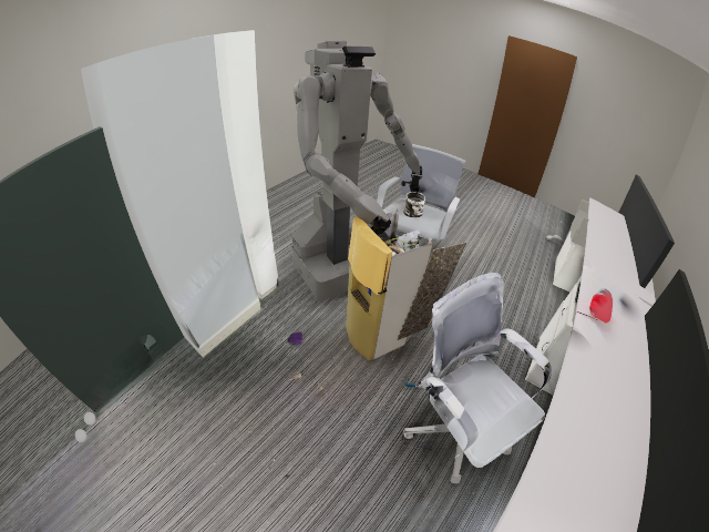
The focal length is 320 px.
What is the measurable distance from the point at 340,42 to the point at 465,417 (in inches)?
75.66

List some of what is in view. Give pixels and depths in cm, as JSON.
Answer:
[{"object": "silver metal drum", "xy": [412, 204], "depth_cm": 235.7}, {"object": "white cabinet", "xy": [545, 345], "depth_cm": 177.4}, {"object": "grey office chair", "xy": [473, 328], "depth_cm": 138.1}]

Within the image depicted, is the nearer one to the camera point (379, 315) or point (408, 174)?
point (379, 315)

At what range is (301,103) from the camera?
1.441m

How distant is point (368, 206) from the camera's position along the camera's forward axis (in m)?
1.533

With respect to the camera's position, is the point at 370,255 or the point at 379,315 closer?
the point at 370,255

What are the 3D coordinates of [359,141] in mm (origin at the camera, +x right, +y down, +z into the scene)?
(28, -693, 1698)

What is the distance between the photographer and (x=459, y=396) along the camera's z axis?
54.77 inches

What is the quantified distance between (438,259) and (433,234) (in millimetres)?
655

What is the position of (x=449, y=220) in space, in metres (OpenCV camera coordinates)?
(0.686, -0.333, 2.248)

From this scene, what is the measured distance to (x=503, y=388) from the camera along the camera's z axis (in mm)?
1407

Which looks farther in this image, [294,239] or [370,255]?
[294,239]

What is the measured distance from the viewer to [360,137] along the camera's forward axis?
5.533 feet

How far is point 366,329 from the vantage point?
1.847 m

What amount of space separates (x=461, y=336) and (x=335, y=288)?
3.744 ft

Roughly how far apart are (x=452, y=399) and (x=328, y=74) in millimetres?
1634

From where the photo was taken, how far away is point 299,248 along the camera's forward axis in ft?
7.598

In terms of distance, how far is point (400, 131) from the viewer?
2.076 meters
